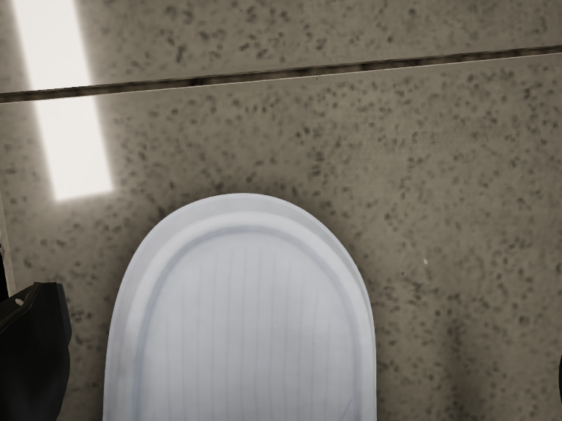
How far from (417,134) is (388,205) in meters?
0.028

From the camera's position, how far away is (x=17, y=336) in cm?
10.1

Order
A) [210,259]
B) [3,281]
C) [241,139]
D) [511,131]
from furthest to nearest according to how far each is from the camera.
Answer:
[3,281] > [511,131] > [241,139] > [210,259]

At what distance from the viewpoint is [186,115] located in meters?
0.195

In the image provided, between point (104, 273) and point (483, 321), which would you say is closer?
point (104, 273)

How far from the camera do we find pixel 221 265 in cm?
18.0

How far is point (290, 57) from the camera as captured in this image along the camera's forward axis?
201mm

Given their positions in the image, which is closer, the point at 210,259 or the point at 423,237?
the point at 210,259

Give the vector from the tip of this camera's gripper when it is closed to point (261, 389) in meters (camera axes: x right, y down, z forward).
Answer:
(-0.013, 0.037, 0.065)

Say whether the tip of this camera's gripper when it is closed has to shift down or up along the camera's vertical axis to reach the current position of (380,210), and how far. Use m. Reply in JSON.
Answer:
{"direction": "up", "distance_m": 0.021}

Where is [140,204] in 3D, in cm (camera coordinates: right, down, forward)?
(-4.7, -0.2, 19.4)

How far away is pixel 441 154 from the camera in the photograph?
21.4 centimetres

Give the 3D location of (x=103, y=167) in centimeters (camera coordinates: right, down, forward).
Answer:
(-5.8, -1.4, 19.0)

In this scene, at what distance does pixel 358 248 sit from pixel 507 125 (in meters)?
0.074

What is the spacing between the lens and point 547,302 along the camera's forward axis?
227 mm

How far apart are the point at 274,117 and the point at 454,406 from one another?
0.129 meters

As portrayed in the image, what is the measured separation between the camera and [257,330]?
7.32 inches

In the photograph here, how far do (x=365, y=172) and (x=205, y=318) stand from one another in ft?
0.251

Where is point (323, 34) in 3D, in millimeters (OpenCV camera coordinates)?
(15, -61, 203)

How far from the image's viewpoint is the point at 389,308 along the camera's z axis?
0.214 metres

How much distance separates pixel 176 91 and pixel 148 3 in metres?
0.030

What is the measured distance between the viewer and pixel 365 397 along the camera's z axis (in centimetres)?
19.0

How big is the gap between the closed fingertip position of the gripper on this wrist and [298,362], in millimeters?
72

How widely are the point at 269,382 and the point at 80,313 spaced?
2.60 inches

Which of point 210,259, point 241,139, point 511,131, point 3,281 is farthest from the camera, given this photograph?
point 3,281

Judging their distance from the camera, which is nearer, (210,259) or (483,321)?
(210,259)

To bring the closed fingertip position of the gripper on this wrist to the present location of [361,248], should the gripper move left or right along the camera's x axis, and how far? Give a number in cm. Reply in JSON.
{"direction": "right", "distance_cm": 2.2}
